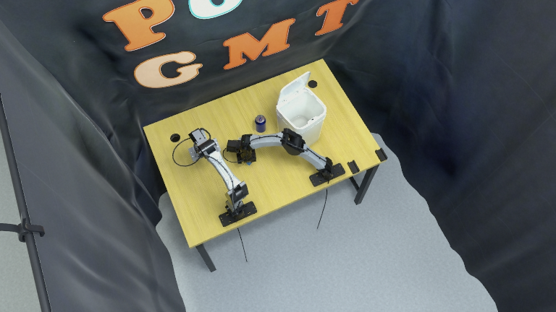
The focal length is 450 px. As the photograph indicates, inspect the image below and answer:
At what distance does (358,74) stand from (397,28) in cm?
46.1

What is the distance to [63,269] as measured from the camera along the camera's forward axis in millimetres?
1141

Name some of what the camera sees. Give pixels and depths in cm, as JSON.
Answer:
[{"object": "white garbage bin", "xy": [311, 115], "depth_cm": 256.8}]

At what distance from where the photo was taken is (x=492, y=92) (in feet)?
6.968

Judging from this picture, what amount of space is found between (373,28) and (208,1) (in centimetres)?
116.4

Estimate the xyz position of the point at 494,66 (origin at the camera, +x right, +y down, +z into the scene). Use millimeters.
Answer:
(984, -406, 2031)

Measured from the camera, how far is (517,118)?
6.732 feet

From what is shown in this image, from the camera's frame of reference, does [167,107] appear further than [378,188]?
No

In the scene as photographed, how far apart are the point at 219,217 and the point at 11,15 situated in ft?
4.335

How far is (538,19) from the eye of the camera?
172.4cm

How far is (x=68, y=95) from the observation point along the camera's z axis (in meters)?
1.834

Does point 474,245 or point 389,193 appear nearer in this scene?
point 474,245

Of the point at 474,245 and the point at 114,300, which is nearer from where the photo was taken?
the point at 114,300

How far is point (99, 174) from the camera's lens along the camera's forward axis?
203.0 cm

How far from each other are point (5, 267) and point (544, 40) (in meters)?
3.348

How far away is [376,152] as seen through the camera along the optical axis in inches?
100.47

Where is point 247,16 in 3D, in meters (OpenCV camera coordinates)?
(-0.134, -0.624, 1.994)

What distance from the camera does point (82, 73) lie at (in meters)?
1.935
